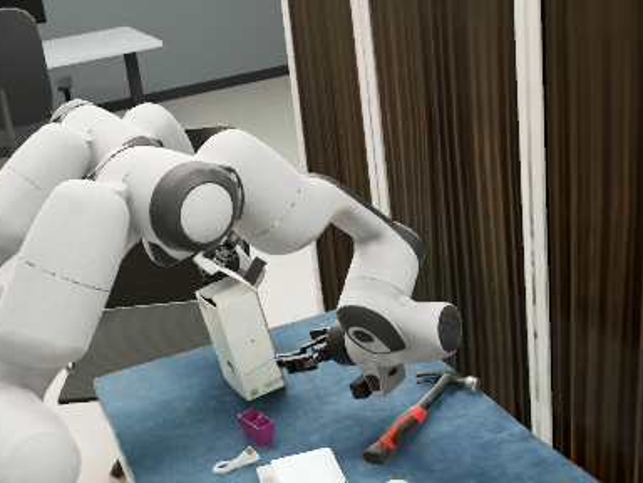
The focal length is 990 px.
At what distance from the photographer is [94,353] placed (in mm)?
2588

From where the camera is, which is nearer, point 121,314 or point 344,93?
point 344,93

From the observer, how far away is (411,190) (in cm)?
197.9

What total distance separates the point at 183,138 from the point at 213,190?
26.74 inches

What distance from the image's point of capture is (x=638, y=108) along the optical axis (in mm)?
1409

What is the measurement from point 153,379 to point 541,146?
2.757ft

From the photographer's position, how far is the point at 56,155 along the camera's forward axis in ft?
4.970

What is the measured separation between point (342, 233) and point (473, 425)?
2.884 feet

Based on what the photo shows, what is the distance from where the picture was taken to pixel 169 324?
2701 mm

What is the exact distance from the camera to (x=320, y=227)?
4.149 feet

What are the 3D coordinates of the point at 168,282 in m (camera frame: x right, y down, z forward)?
(-0.440, 0.118, 2.819)

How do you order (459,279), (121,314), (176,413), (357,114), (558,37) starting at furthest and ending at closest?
(121,314), (357,114), (459,279), (176,413), (558,37)

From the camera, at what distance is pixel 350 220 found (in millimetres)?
1369

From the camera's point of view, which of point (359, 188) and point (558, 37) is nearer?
point (558, 37)

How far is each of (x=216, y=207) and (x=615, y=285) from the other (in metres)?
0.740

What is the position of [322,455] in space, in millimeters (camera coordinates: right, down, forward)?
(1, 336, 1553)

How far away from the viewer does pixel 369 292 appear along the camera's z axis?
54.09 inches
